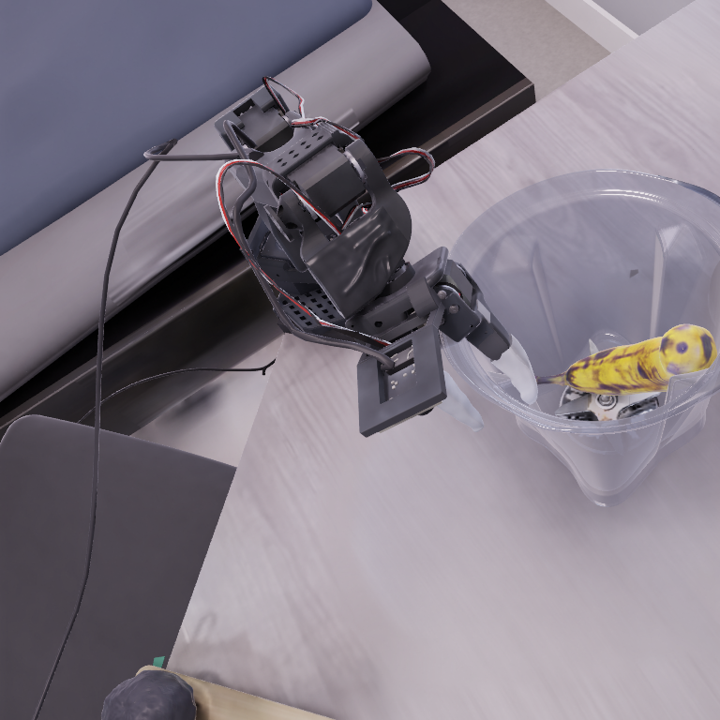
Which of these two is further from the camera: pixel <596, 597>, pixel <255, 307>? Answer in a sentence. Of pixel <596, 597> and pixel <255, 307>, the more distant from the viewpoint is pixel <255, 307>.
Tell me the distance from the camera to pixel <258, 322>. Report lengths in centimeters. No need to be exact. Tell me briefly. From the lens, pixel <258, 322> is about 164 cm away.
I need to know: is pixel <537, 77> nearer the camera than the yellow banana at <675, 355> is? Yes or no? No.
Work out how far pixel <163, 621> is from the camera's viewpoint. Report lengths in centimeters. No need to be exact. Tell me briefly. Judging by eye, pixel <163, 621> is 93 cm from the camera.
Between pixel <255, 307> and the yellow banana at <675, 355>, what's the distance? Report lengths in centimeters. No need to be exact. Answer in a sentence. The actual distance between pixel <255, 307> and the yellow banana at <675, 355> is close to 120 cm.
So how far away from us is pixel <352, 499> in this picture? Report lengths in centimeters. No need to be exact. Tell me briefly. Judging by eye, pixel <352, 499> is 68 cm from the camera.
Determine the distance from pixel <596, 597> to pixel <664, 625>. Report lengths in centimeters. No need to be exact. Tell me briefly. The distance from pixel <596, 597> to pixel <664, 625> is 5 cm.
Please tell me the depth of pixel <664, 625> as seen from the camera. Report lengths in centimeters. No need to be exact. Tell me briefly. The camera is separated from pixel <664, 625> by 57 cm.
